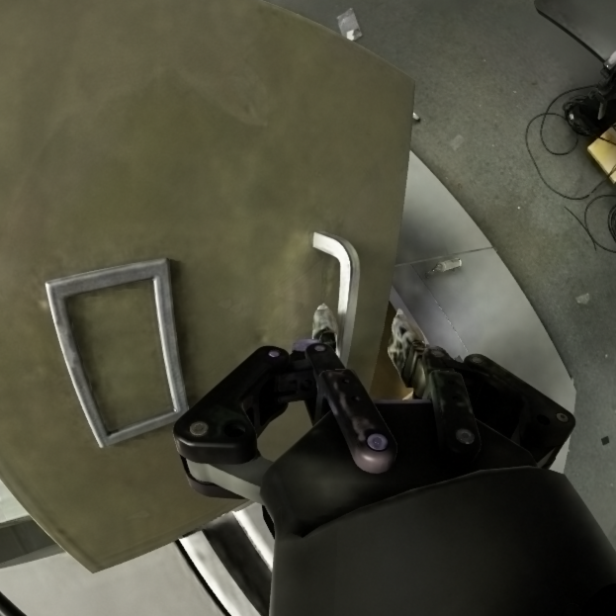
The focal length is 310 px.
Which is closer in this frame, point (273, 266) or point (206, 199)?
point (206, 199)

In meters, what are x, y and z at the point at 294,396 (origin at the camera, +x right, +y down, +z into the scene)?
(-0.005, 0.034, 0.119)

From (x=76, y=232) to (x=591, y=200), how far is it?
1.27 meters

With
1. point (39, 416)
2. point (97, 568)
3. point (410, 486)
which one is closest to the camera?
point (410, 486)

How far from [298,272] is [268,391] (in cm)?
8.1

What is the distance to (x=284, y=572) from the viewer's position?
0.04 metres

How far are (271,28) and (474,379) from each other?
0.19 m

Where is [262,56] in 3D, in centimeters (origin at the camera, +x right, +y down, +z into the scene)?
(-2.1, -11.9, 11.3)

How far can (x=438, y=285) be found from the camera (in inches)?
22.25

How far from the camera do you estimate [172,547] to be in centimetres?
26.4

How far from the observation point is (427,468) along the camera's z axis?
7.0 centimetres

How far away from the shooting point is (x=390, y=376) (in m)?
0.44

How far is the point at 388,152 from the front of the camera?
0.646ft

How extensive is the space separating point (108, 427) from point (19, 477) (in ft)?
0.21

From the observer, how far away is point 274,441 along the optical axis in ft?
0.73

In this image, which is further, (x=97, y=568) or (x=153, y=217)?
(x=97, y=568)

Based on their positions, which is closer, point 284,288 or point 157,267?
point 157,267

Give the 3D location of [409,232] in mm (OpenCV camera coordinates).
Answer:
(216, -160, 625)

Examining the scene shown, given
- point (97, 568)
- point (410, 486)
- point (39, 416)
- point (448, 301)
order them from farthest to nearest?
point (448, 301) → point (97, 568) → point (39, 416) → point (410, 486)

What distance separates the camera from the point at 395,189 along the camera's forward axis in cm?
21.6

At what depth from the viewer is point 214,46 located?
97 mm

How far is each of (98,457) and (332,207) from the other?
0.20 meters
